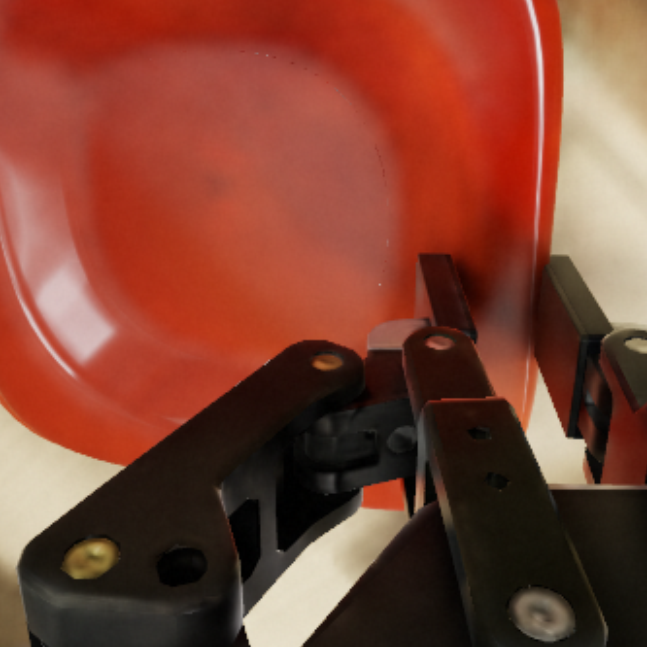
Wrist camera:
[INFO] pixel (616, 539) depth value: 90 mm
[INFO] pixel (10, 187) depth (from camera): 191 mm
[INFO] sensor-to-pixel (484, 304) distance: 164 mm
